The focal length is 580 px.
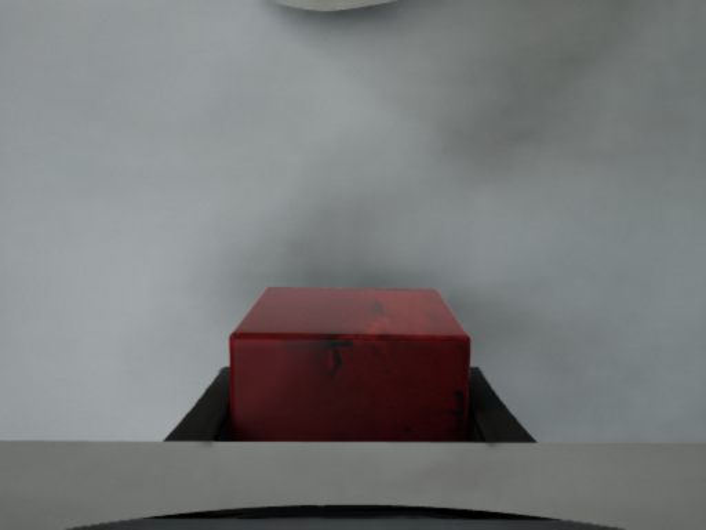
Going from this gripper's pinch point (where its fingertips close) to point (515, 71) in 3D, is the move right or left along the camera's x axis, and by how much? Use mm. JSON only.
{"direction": "right", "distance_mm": 50}

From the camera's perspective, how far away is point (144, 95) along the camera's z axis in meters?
0.190

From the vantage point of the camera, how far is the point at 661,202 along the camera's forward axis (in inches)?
7.07

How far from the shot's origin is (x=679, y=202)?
179 millimetres

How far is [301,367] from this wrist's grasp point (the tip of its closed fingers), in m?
0.030

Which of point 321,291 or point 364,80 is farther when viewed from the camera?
point 364,80

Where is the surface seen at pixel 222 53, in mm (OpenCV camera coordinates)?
(-41, -67, 186)

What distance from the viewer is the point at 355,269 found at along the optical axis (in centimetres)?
19.1

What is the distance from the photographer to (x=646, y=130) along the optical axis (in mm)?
177

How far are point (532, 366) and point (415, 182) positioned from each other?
71 mm

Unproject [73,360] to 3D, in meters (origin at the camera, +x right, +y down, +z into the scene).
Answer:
(-0.098, 0.034, 0.205)

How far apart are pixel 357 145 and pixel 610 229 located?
3.28 inches

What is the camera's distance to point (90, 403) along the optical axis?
8.14 inches

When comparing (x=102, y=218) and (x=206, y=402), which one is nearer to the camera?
(x=206, y=402)

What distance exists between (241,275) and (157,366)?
0.045 metres

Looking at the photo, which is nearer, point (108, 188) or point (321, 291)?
point (321, 291)

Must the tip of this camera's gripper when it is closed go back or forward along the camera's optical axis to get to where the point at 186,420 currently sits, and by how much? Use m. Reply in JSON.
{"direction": "back", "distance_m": 0.027}

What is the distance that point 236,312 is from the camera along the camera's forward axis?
19.7 centimetres

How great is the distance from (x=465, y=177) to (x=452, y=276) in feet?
0.105

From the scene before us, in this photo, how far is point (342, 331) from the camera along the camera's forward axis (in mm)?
121

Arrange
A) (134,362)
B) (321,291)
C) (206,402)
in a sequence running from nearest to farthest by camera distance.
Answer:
(206,402)
(321,291)
(134,362)

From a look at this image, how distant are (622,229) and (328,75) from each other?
10.4 cm

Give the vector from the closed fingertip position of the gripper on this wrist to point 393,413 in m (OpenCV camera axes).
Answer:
(0.009, -0.002, -0.025)

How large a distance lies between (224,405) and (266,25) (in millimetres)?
121

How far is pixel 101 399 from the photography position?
0.676 ft

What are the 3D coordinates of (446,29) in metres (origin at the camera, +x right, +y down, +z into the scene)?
(0.028, -0.072, 0.179)

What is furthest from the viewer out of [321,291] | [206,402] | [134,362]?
[134,362]
